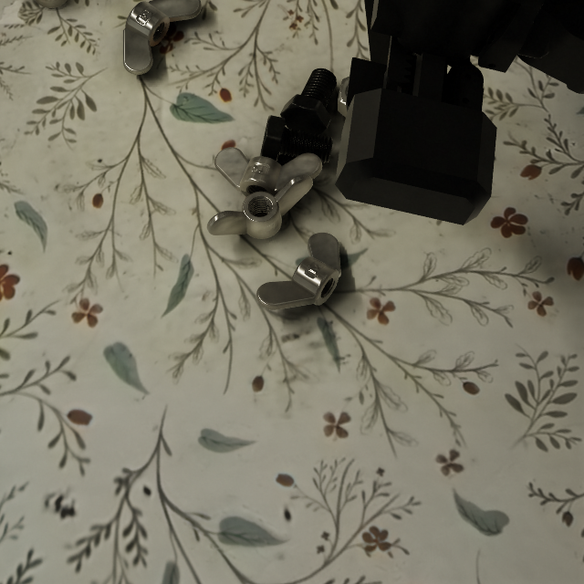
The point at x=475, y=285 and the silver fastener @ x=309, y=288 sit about 3 inches from each other.
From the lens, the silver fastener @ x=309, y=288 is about 30 inches away.
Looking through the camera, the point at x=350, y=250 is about 31 inches away.
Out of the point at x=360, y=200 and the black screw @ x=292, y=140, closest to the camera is the point at x=360, y=200.
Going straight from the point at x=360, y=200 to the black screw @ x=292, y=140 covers 6 inches.
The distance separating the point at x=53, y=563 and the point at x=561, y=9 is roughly 13 inches.
